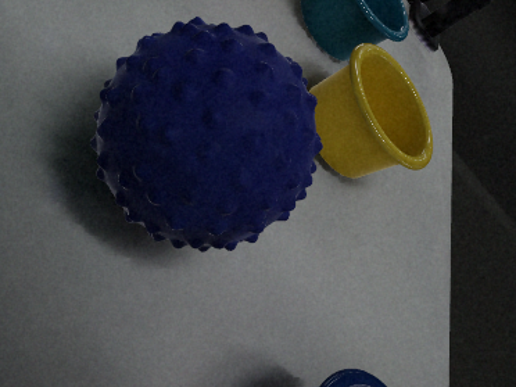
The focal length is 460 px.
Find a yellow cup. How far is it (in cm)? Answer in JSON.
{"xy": [380, 118], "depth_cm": 33.1}
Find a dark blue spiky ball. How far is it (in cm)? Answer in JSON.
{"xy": [201, 124], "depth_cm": 13.5}
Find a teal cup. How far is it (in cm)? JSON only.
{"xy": [330, 14], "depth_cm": 32.9}
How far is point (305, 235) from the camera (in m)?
0.262
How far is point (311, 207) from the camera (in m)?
0.274
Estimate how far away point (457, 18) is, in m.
0.475
